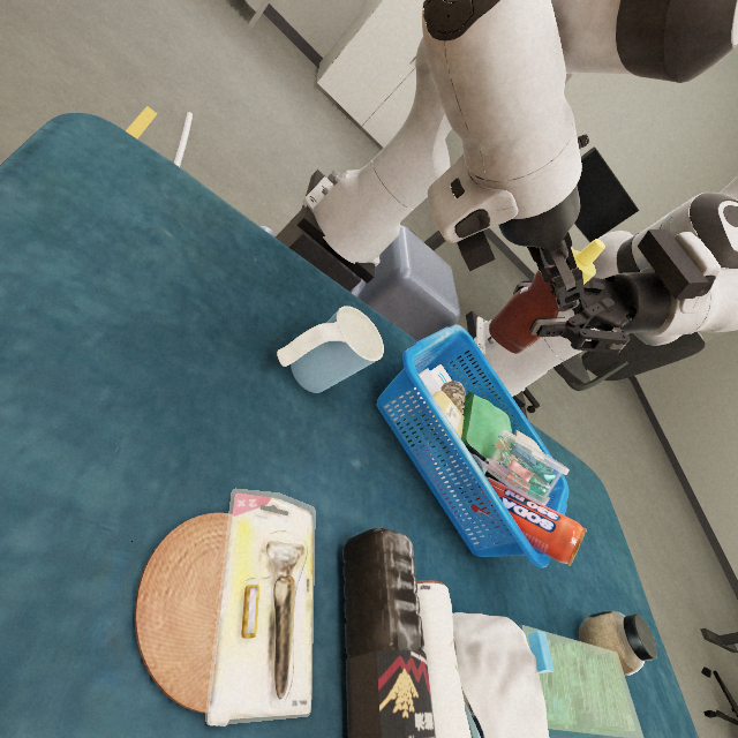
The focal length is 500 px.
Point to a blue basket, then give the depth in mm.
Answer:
(458, 343), 884 mm

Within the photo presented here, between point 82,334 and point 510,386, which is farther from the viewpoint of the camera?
point 510,386

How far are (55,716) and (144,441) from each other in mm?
210

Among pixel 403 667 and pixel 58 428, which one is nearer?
pixel 58 428

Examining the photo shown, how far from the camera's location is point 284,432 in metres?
0.590

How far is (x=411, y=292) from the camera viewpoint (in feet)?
3.523

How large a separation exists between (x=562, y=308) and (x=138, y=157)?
570 millimetres

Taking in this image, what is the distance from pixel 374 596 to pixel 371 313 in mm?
521

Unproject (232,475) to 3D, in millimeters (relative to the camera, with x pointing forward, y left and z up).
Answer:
(508, 140, -109)

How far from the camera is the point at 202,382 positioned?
0.541m

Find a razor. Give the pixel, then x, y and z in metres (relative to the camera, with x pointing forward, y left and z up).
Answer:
[248,649], at (0.424, 0.103, -0.240)

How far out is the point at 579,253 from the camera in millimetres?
539

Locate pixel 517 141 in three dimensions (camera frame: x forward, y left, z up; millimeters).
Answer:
(363, -108, 166)

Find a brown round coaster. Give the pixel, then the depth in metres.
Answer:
(183, 644), 0.391 metres

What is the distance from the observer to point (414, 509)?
69.5 centimetres

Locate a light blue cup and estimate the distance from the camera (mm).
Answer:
[314,367], 627 mm

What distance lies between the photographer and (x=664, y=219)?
0.671 meters

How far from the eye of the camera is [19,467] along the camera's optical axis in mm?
376

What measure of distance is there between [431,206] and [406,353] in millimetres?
263

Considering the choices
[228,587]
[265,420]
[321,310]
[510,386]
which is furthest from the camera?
[510,386]

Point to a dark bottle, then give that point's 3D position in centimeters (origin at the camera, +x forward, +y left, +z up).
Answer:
[379, 593], at (48.9, -1.1, -22.1)

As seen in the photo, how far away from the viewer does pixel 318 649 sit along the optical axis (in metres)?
0.478

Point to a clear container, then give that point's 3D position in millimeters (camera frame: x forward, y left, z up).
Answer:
(537, 489), at (664, -226, -161)
